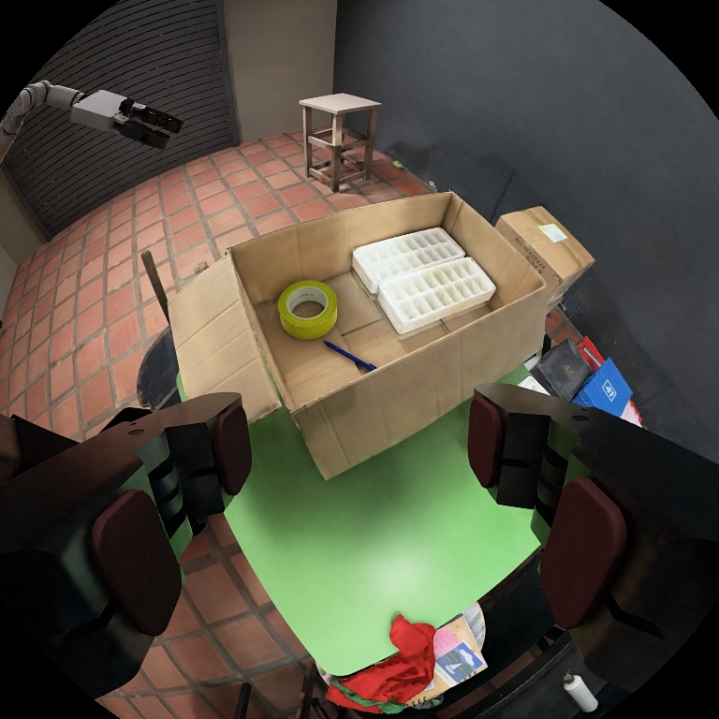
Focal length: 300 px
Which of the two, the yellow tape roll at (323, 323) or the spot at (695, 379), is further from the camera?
spot at (695, 379)

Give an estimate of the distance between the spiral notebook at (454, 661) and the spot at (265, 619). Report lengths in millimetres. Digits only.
849

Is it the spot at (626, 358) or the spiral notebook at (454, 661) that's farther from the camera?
spot at (626, 358)

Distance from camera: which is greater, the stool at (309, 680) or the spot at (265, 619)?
spot at (265, 619)

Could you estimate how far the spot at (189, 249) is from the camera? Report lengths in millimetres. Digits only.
1588

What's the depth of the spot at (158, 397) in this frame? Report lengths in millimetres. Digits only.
527

